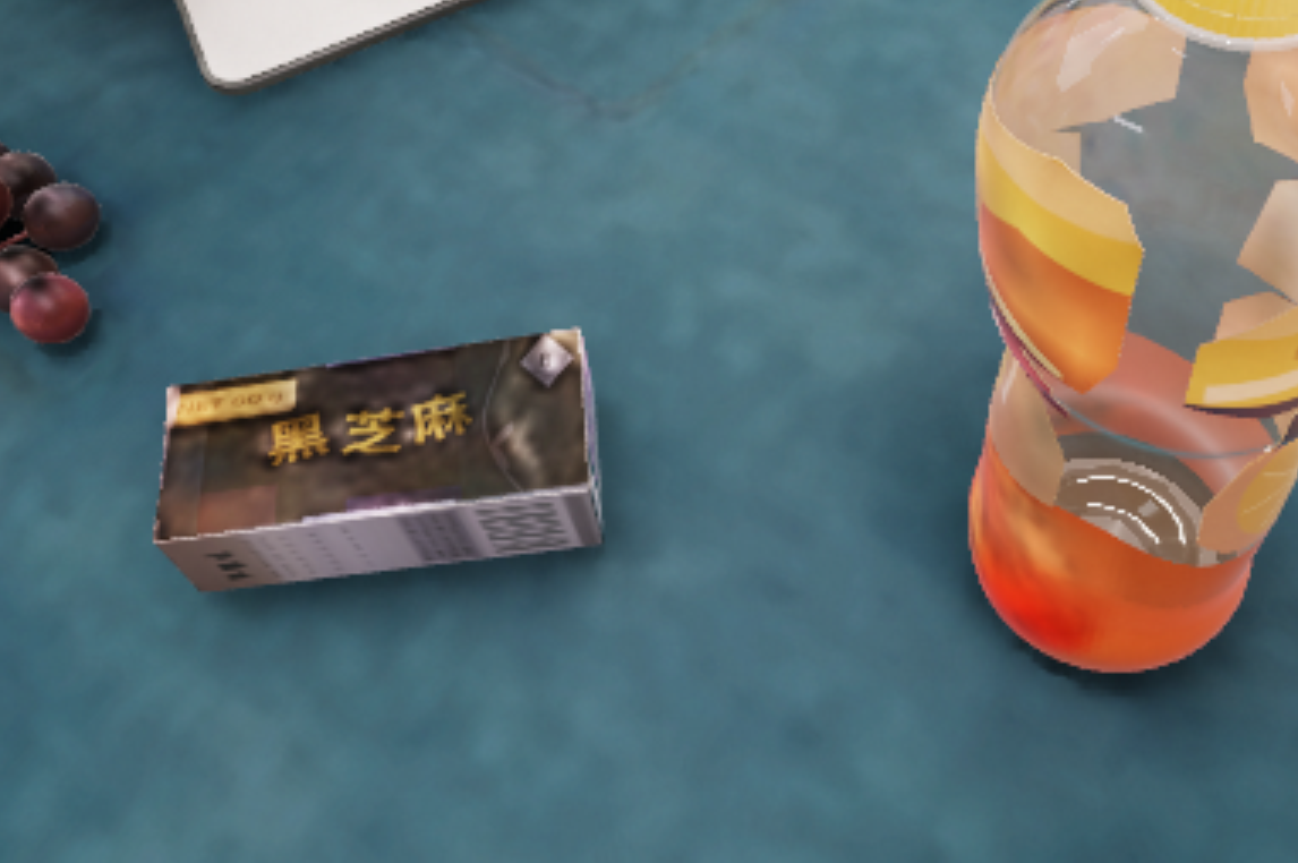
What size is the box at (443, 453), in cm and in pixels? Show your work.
True span ≈ 10.8 cm
Opposite edges: (160, 488), (597, 435)
Span in pixels = √((597 - 160)² + (488 - 435)²) = 440 px
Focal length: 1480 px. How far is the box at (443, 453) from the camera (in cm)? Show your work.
Depth = focal length × true span / span in pixels = 1480 × 10.8 / 440 = 36.3 cm
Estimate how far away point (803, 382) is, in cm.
40.4
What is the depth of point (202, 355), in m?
0.428
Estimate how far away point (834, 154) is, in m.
0.452
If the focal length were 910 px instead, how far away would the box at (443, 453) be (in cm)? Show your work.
Depth = focal length × true span / span in pixels = 910 × 10.8 / 440 = 22.3 cm
